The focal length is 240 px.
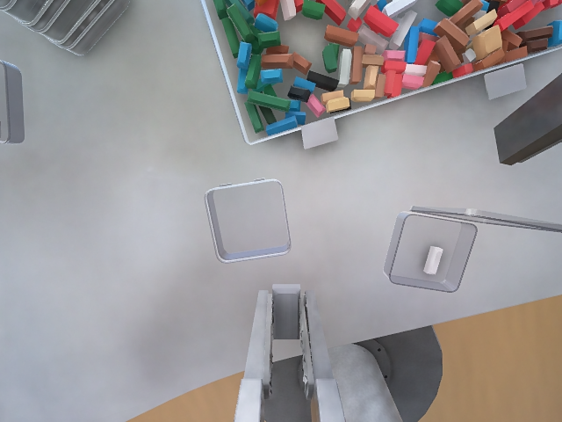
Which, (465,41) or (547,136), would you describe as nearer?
(547,136)

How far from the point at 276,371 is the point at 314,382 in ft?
2.287

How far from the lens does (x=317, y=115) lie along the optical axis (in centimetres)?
17.0

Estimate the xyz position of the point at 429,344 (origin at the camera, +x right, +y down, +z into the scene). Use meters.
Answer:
(0.401, 0.358, 0.655)

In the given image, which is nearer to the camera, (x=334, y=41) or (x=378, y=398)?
(x=334, y=41)

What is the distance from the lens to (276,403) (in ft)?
2.257

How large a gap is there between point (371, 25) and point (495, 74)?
87 millimetres

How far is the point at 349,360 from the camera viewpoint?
1.931 ft

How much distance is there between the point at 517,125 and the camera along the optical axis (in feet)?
0.272

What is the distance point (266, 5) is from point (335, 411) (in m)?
0.210

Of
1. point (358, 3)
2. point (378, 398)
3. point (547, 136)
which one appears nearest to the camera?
point (547, 136)

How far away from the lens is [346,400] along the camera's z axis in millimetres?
502

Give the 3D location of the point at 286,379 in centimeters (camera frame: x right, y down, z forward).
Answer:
(1.6, 46.6, 67.4)

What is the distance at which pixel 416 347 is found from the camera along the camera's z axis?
0.657m

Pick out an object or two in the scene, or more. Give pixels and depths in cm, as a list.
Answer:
- empty clear small box [261, 232]: 17.3 cm
- small clear plastic box [414, 239]: 19.2 cm

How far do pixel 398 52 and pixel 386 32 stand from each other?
15mm

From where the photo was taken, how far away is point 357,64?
161 mm

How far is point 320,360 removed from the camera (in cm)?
9.3
